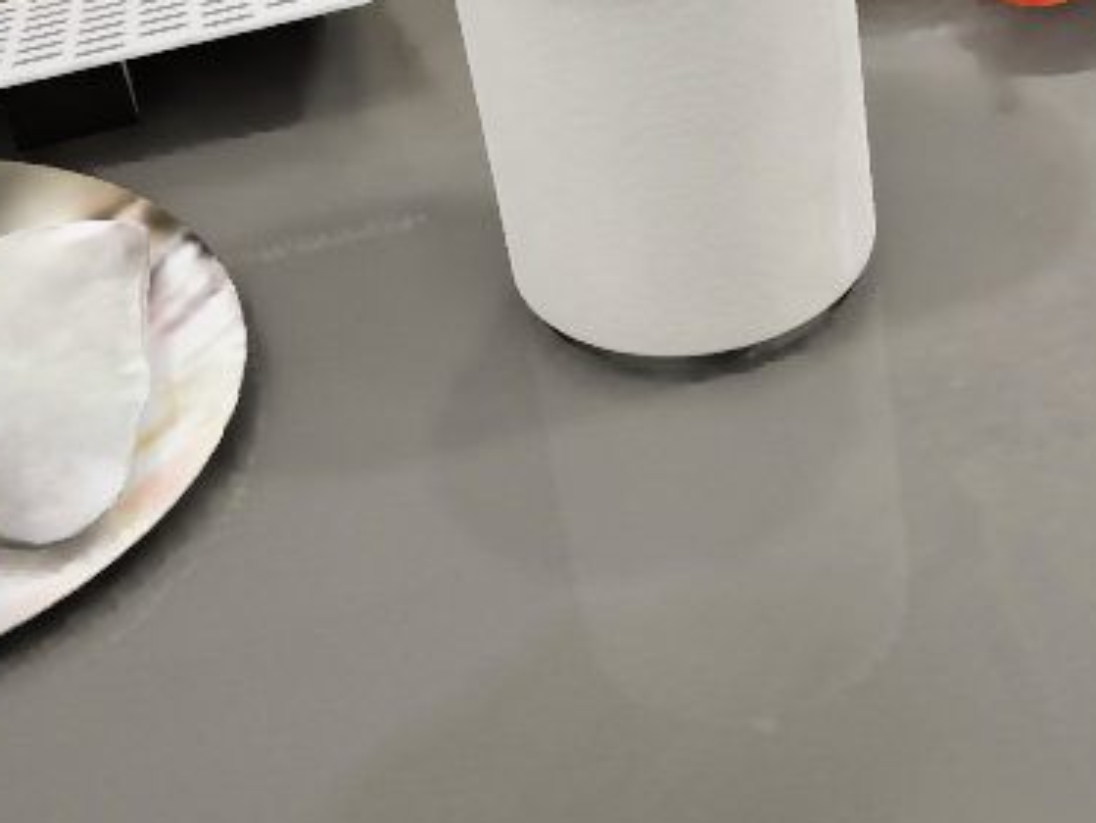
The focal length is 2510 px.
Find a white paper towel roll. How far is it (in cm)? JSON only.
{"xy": [653, 130], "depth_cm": 99.8}
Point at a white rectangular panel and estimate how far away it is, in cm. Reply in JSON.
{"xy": [36, 80], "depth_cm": 123.6}
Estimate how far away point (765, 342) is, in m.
1.083
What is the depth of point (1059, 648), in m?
0.941
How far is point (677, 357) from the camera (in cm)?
107.8
